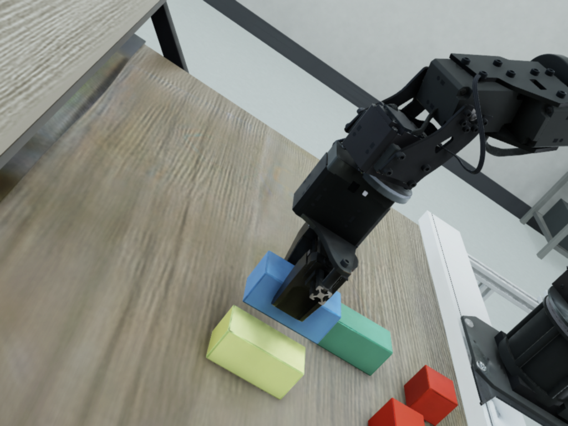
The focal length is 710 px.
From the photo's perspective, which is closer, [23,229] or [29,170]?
[23,229]

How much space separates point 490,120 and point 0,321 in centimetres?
29.4

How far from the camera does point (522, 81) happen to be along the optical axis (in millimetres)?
405

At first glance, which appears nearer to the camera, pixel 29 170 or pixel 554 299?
pixel 29 170

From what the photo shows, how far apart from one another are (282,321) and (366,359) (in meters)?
0.120

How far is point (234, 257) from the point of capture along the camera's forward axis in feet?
1.920

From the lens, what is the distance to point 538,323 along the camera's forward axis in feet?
2.377

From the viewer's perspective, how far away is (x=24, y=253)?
441 millimetres

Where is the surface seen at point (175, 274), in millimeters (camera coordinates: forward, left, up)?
(519, 79, -45)

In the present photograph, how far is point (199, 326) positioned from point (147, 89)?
0.329 metres

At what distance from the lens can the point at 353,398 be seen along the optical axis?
53.4 centimetres

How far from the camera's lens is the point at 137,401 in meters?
0.405

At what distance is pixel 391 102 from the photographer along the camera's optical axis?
42.0 cm

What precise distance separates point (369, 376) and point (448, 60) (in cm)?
27.3

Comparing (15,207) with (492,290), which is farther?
(492,290)

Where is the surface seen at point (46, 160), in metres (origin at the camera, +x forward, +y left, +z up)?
(0.531, 0.178, 0.040)

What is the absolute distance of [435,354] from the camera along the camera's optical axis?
66.9cm
